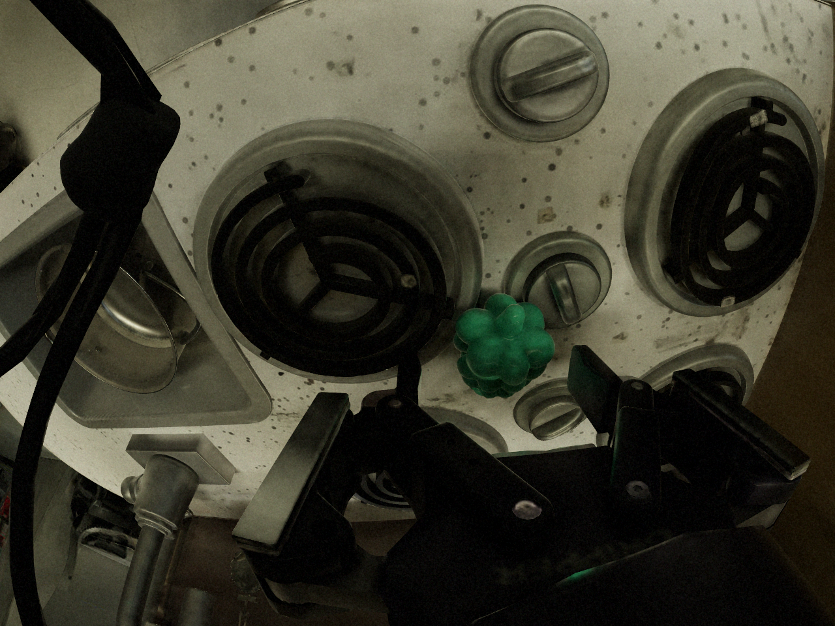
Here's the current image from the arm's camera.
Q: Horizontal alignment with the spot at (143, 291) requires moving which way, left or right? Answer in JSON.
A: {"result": "left"}
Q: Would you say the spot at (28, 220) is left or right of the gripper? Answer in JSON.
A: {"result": "left"}
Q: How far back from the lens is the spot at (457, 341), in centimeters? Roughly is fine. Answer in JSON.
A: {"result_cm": 17}
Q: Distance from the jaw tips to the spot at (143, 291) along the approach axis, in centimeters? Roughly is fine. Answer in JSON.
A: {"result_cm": 3}
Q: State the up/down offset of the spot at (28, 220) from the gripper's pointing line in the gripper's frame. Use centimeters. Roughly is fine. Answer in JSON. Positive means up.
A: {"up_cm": 8}
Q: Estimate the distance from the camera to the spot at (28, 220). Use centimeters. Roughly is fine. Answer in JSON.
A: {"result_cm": 15}
